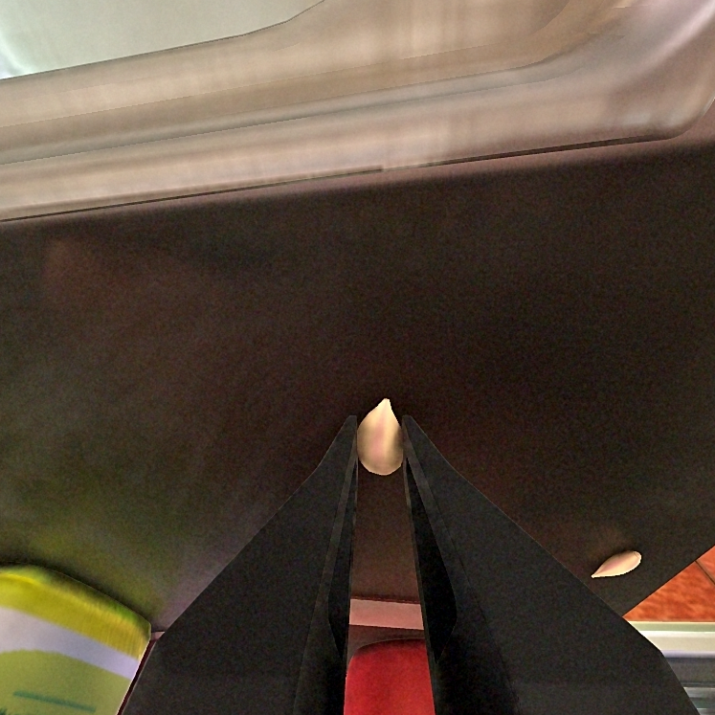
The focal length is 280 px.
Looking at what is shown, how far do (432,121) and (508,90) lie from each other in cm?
1.8

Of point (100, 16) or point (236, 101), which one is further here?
point (100, 16)

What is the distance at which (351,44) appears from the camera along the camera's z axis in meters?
0.073

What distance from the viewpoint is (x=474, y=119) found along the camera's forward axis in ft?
0.217

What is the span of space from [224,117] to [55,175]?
1.90 inches

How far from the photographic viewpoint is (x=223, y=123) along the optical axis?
0.247 ft

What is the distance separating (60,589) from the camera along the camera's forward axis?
220 mm

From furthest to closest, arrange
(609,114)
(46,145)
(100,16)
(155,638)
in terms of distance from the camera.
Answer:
(155,638)
(100,16)
(46,145)
(609,114)

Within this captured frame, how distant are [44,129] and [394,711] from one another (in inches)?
17.47

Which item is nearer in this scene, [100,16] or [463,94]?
[463,94]

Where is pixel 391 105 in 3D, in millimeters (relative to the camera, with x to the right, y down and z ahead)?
(8, -61, 68)

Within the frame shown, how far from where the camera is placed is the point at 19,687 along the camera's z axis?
0.609 ft

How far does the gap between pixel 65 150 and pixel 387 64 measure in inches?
3.59

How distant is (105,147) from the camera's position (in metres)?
0.076

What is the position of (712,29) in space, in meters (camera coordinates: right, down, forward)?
(0.073, -0.067, 0.056)

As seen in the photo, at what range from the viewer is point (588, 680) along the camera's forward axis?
2.9cm

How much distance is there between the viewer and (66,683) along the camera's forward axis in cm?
20.9
